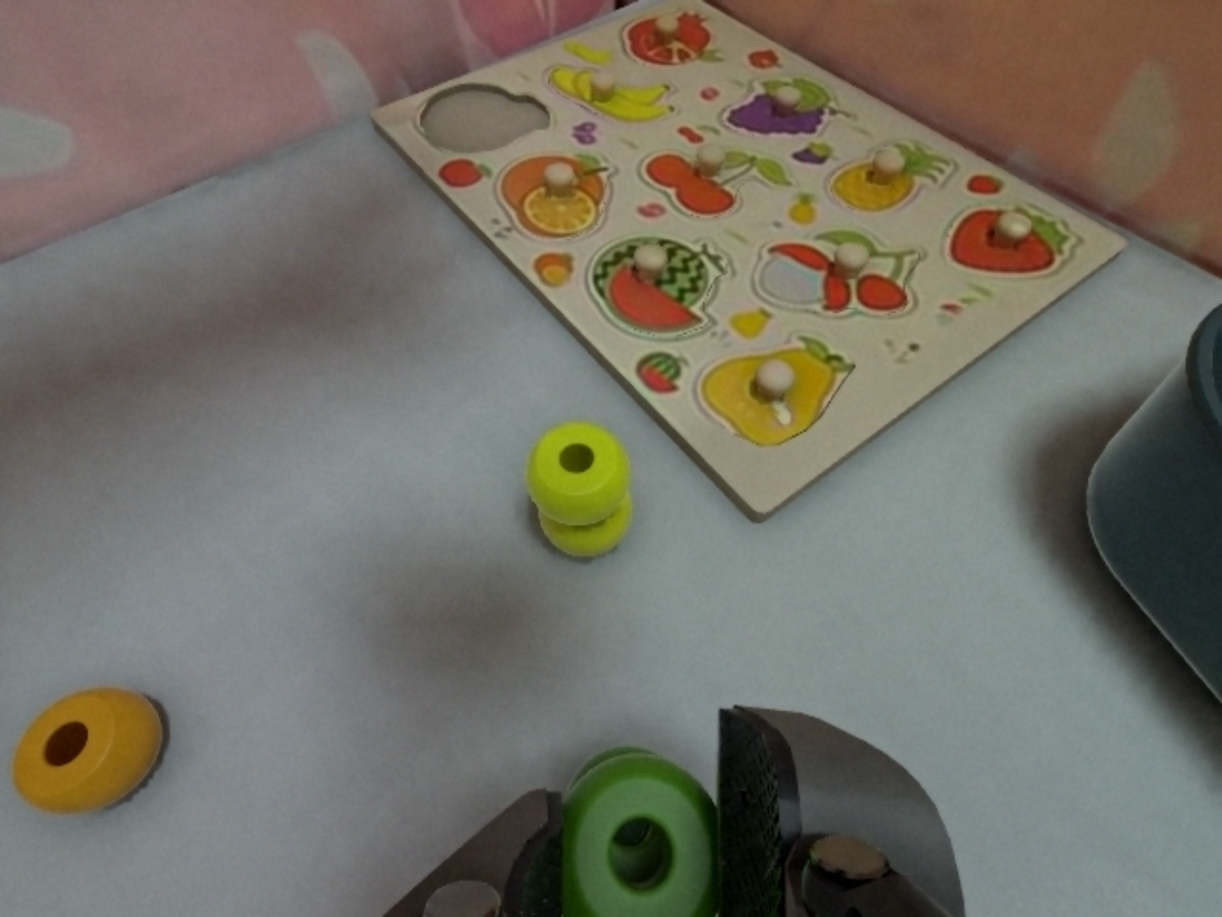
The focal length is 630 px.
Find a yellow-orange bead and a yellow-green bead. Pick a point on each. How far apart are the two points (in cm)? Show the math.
Yellow-orange bead: at (117, 725), depth ~ 16.6 cm
Yellow-green bead: at (562, 459), depth ~ 19.0 cm
Offset across the image ~ 13.5 cm
Depth offset = 19.0 - 16.6 = 2.4 cm
Distance = sqrt(offset across the image**2 + depth offset**2) = sqrt(13.5**2 + 2.4**2) = 13.7 cm
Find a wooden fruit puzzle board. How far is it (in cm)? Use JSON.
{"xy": [524, 109], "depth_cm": 34.4}
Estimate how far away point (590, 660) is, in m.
0.192
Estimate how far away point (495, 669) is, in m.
0.191
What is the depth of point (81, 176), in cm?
28.5
